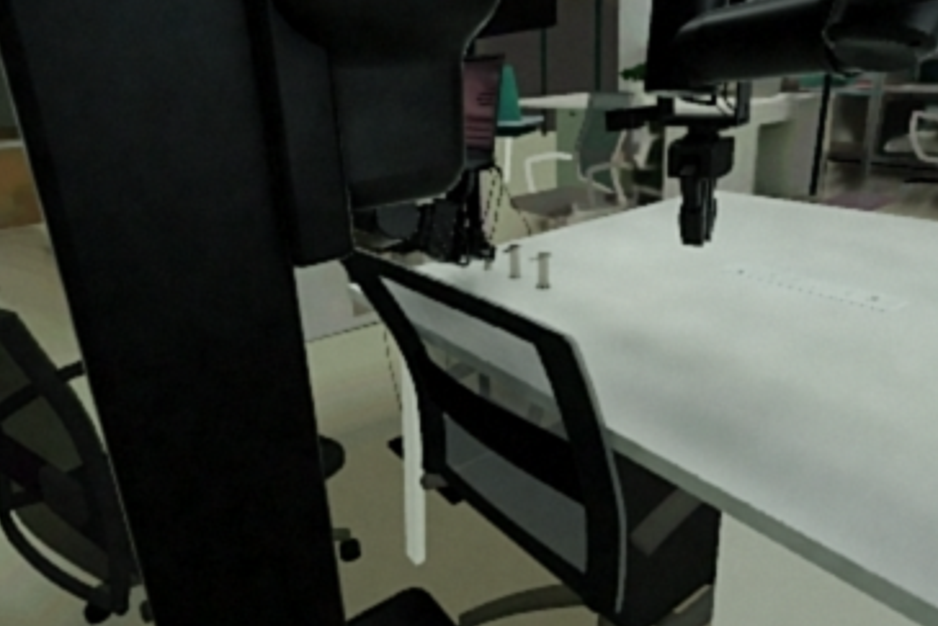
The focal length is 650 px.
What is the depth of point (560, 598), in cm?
125.4
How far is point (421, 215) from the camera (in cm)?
108.6
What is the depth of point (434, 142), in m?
0.598
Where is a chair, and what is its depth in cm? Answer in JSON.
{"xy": [578, 519], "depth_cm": 91.0}
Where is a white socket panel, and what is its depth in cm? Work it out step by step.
Position in the image: (885, 302)
Opposite edges: (731, 265), (898, 306)
Apparent size = sqrt((898 - 731)**2 + (306 - 265)**2) = 172 px
Physical size ~ 28.1 cm
Distance = focal length * physical size / apparent size = 650 * 28.1 / 172 = 106.2 cm
